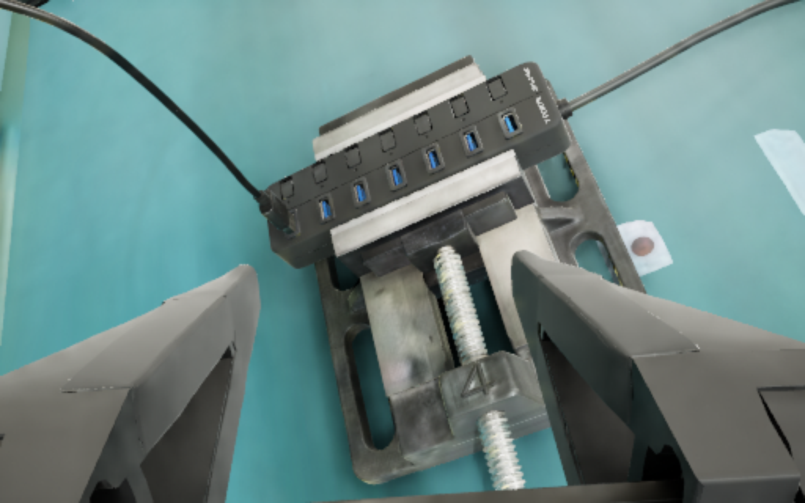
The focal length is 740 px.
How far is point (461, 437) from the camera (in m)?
0.336
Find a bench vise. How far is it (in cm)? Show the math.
Location: (437, 220)
Opposite edges: (413, 193), (525, 435)
Size in pixels = √((525 − 413)² + (435 − 193)²) = 267 px
True size ≈ 12.8 cm
Depth = focal length × true size ÷ size in pixels = 740 × 12.8 ÷ 267 = 35.5 cm
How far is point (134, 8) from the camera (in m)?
0.647
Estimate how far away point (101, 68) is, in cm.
62.8
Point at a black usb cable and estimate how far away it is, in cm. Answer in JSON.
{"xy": [32, 10], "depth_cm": 24.3}
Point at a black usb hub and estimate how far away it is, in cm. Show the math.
Location: (319, 203)
Opposite edges: (269, 238), (564, 97)
Size in pixels = √((564 − 269)² + (238 − 97)²) = 327 px
True size ≈ 16.8 cm
Depth = focal length × true size ÷ size in pixels = 740 × 16.8 ÷ 327 = 38.0 cm
